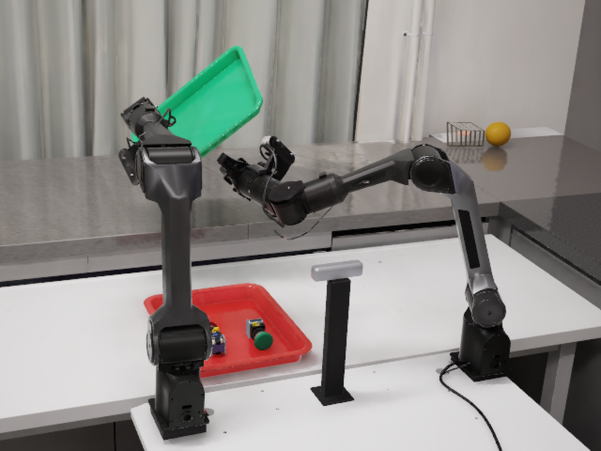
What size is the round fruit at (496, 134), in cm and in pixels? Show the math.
Physical size ~ 7.4 cm
Endpoints: (489, 142), (507, 125)
Size in pixels = sqrt((507 - 489)**2 + (142 - 125)**2) = 25 px
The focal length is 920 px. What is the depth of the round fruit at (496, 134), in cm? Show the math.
Depth = focal length * physical size / size in pixels = 920 * 7.4 / 25 = 272.3 cm
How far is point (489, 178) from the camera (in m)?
2.52
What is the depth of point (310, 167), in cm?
253.0
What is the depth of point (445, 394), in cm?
165.3
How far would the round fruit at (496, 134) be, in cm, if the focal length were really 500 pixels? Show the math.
Depth = focal length * physical size / size in pixels = 500 * 7.4 / 25 = 148.0 cm
